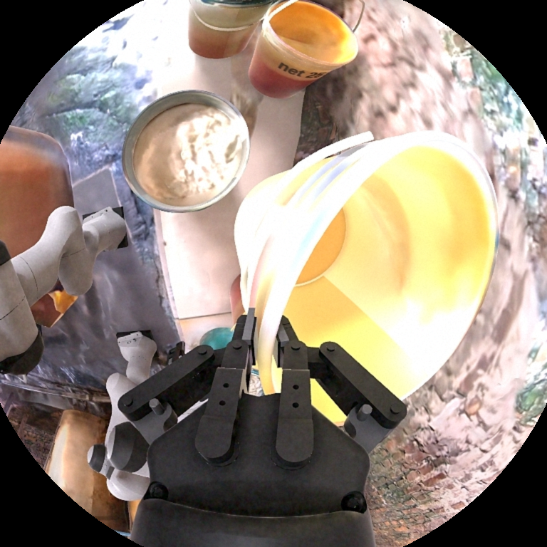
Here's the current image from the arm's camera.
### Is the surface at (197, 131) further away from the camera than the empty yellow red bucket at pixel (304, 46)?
no

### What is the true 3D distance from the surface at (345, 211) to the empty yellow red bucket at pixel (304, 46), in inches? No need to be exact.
30 in

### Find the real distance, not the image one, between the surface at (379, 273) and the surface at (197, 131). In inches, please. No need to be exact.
21 in

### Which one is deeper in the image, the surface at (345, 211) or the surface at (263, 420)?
the surface at (345, 211)

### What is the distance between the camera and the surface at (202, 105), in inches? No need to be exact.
15 in

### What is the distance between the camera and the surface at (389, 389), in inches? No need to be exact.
9 in

